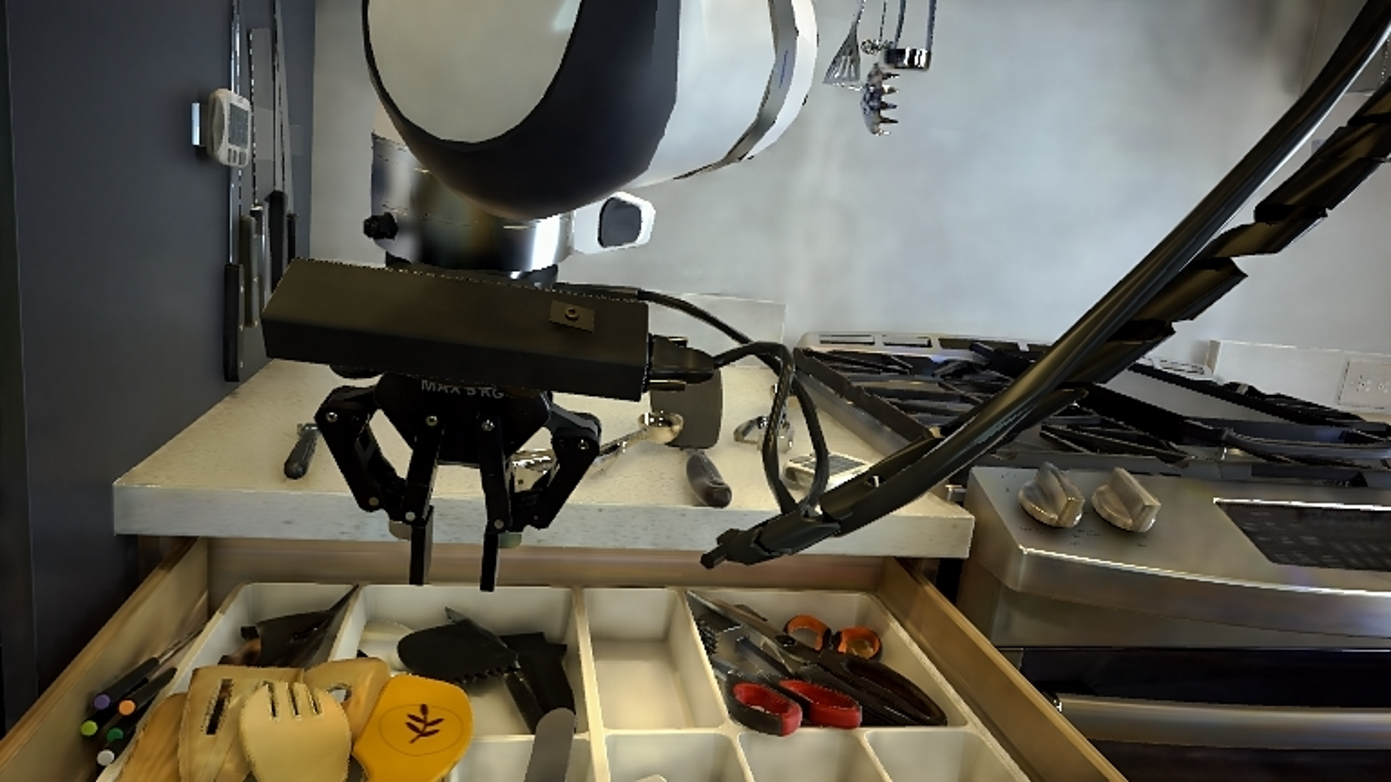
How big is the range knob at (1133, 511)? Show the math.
Actual size: about 5.2 cm
Edges: (1104, 485), (1150, 526)
Apparent size = sqrt((1150 - 1104)^2 + (526 - 485)^2) = 62 px
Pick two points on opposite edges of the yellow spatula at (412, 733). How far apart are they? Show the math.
Actual size: about 6.5 cm
Edges: (371, 713), (461, 757)
Apparent size = sqrt((461 - 371)^2 + (757 - 713)^2) = 100 px
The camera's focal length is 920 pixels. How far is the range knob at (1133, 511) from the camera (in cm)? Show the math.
Depth = focal length * actual size / apparent size = 920 * 5.2 / 62 = 77.2 cm
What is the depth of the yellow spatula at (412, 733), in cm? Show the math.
Depth = focal length * actual size / apparent size = 920 * 6.5 / 100 = 59.8 cm
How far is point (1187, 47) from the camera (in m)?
1.44
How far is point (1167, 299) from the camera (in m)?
0.24
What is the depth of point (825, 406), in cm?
113.9
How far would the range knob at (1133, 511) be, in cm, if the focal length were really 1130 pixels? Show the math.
Depth = focal length * actual size / apparent size = 1130 * 5.2 / 62 = 94.8 cm
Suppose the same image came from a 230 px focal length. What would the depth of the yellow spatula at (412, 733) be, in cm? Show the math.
Depth = focal length * actual size / apparent size = 230 * 6.5 / 100 = 14.9 cm
